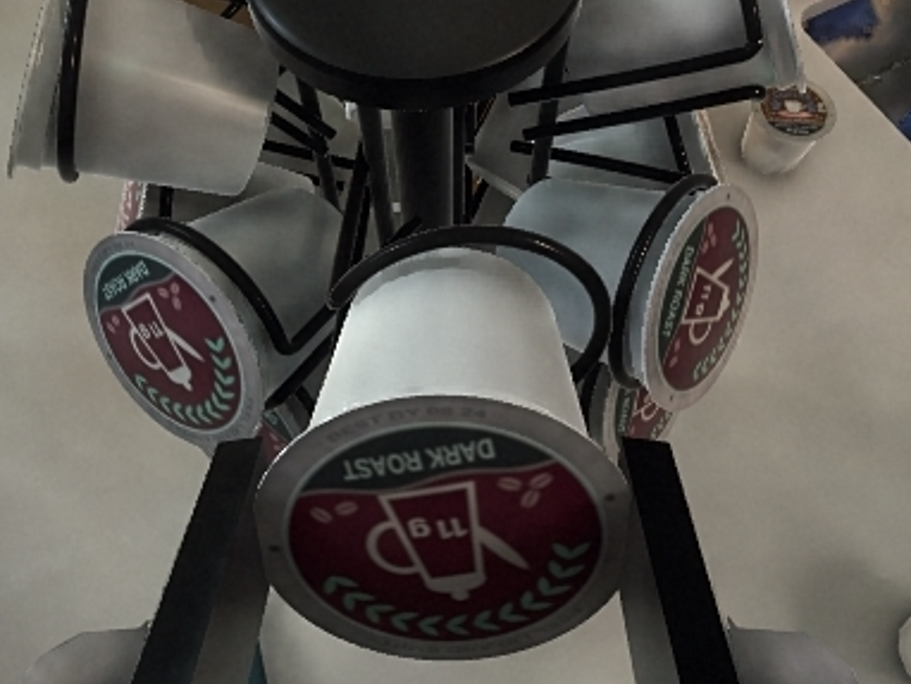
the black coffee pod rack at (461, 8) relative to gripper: Right by 0.2 cm, up by 4.9 cm, forward by 6.5 cm.
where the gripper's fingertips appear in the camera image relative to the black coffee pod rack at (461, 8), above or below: Below.
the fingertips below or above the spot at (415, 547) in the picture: Above.
